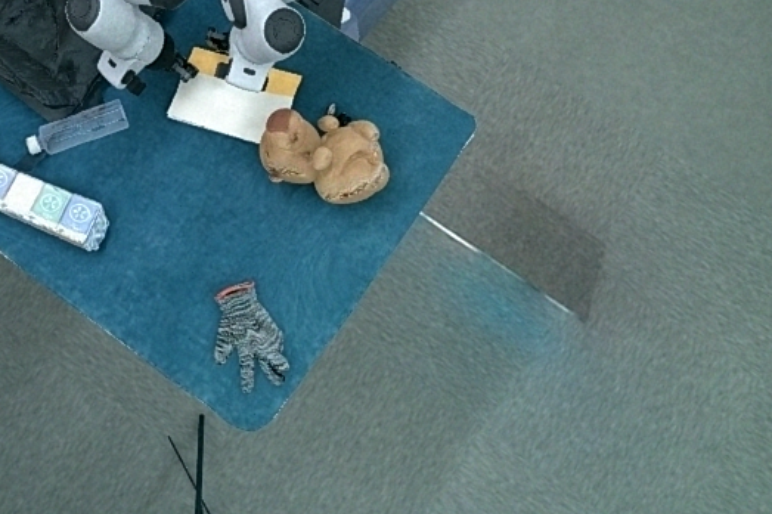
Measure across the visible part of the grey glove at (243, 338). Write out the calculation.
Actual size ≈ 11.7 cm
Edges: (215, 345), (280, 329)
Size in the image = √((280 − 215)² + (345 − 329)²) = 67 px
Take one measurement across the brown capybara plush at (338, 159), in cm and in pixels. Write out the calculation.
Actual size ≈ 22.7 cm
Edges: (259, 147), (388, 168)
Size in the image = √((388 − 259)² + (168 − 147)²) = 131 px
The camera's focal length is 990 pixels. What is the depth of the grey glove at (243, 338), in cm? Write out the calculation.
Depth = focal length × actual size / size in the image = 990 × 11.7 / 67 = 172.9 cm
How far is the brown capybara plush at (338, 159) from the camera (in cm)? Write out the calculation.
Depth = focal length × actual size / size in the image = 990 × 22.7 / 131 = 171.5 cm
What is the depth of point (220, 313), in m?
1.756
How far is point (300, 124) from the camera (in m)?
1.715
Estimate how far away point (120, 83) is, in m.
1.704
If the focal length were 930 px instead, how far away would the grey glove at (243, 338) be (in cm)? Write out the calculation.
Depth = focal length × actual size / size in the image = 930 × 11.7 / 67 = 162.4 cm
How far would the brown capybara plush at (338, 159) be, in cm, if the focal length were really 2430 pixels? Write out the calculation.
Depth = focal length × actual size / size in the image = 2430 × 22.7 / 131 = 421.1 cm
